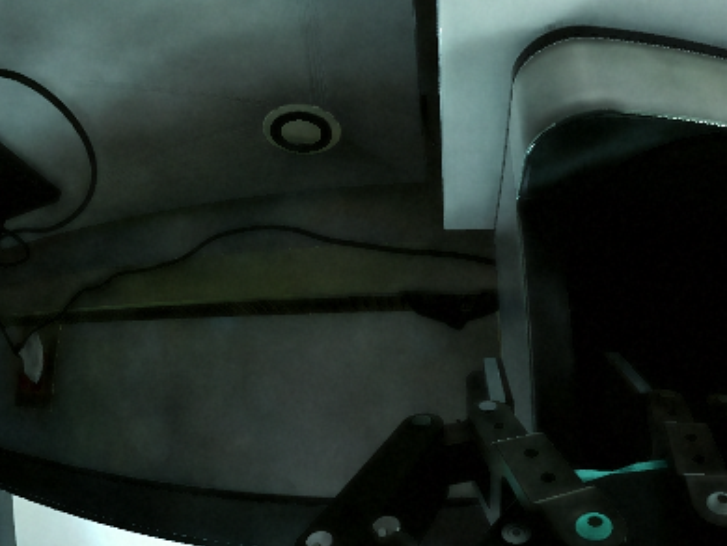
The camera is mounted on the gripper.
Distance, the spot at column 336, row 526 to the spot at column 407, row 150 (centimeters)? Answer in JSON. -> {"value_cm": 40.0}
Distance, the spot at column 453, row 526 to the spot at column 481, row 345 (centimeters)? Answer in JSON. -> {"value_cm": 19.2}
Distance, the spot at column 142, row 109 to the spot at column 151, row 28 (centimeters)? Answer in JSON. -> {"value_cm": 10.3}
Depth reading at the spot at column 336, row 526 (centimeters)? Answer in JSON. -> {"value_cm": 7.4}
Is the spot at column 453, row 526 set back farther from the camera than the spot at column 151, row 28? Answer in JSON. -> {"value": true}
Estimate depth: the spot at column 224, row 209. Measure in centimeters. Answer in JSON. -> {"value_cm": 57.1}
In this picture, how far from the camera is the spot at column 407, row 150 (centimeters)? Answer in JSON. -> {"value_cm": 43.0}
